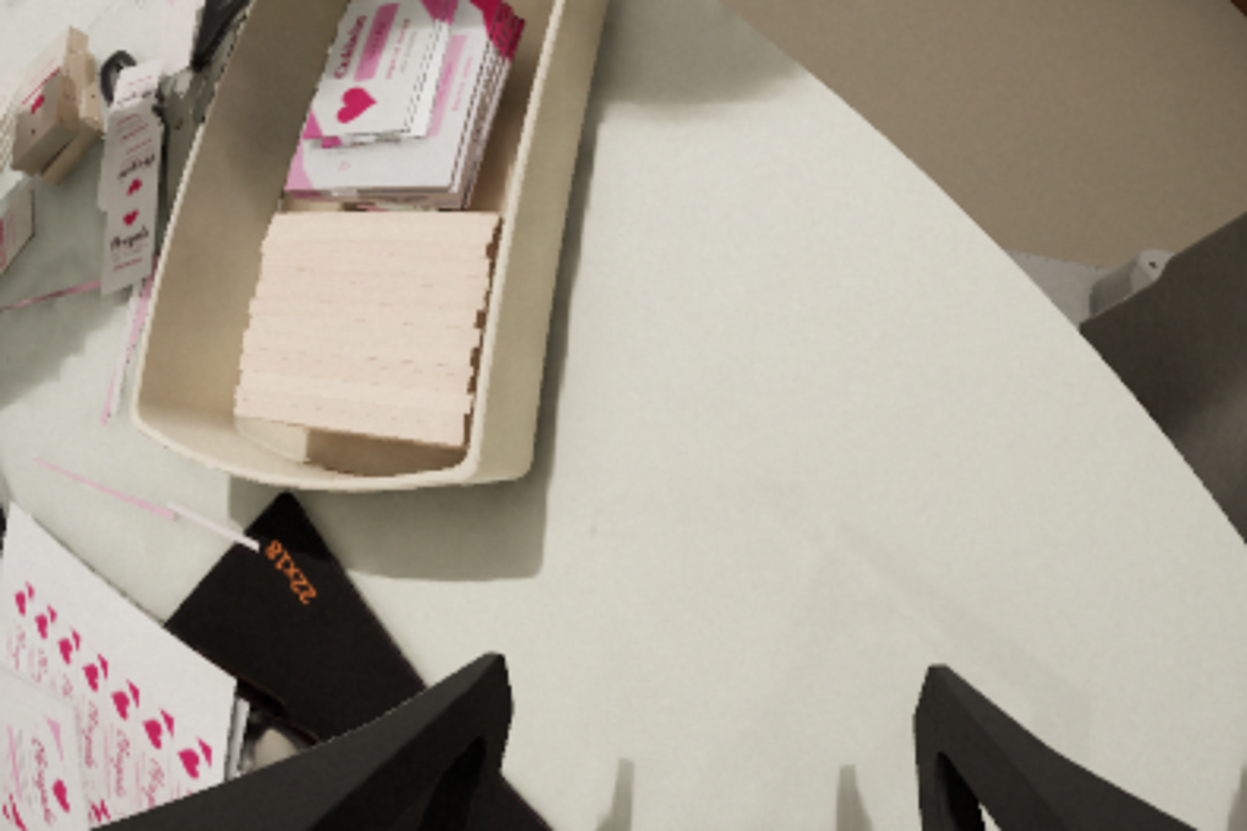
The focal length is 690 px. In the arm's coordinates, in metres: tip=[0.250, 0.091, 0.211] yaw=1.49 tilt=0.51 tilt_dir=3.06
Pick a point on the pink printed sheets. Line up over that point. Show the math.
Pink printed sheets: pixel (26, 715)
Spot straight below the gripper: (722, 591)
Error right in the image ~ -0.352 m
Error up in the image ~ -0.121 m
Image right, in the arm's axes = (cos(yaw), sin(yaw)) = (cos(1.49), sin(1.49)) = (0.081, 0.997)
Image up, in the arm's axes = (-sin(yaw), cos(yaw)) = (-0.997, 0.081)
Move = error right * image right + error up * image up = -0.352 * (0.081, 0.997) + (-0.121) * (-0.997, 0.081) = (0.092, -0.361) m
Goal = tip + move = (0.250, 0.091) + (0.092, -0.361) = (0.342, -0.270) m
Length of the move = sqrt(0.092**2 + (-0.361)**2) = 0.373 m
Already lined up (within 0.02 m)? 0.373 >= 0.02, so no
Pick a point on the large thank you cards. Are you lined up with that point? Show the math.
Large thank you cards: pixel (462, 124)
Spot straight below the gripper: (722, 591)
Error right in the image ~ -0.096 m
Error up in the image ~ 0.150 m
Image right, in the arm's axes = (cos(yaw), sin(yaw)) = (cos(1.49), sin(1.49)) = (0.081, 0.997)
Image up, in the arm's axes = (-sin(yaw), cos(yaw)) = (-0.997, 0.081)
Move = error right * image right + error up * image up = -0.096 * (0.081, 0.997) + 0.150 * (-0.997, 0.081) = (-0.157, -0.084) m
Goal = tip + move = (0.250, 0.091) + (-0.157, -0.084) = (0.093, 0.007) m
Length of the move = sqrt((-0.157)**2 + (-0.084)**2) = 0.178 m
Lined up (within 0.02 m)? 0.178 >= 0.02, so no
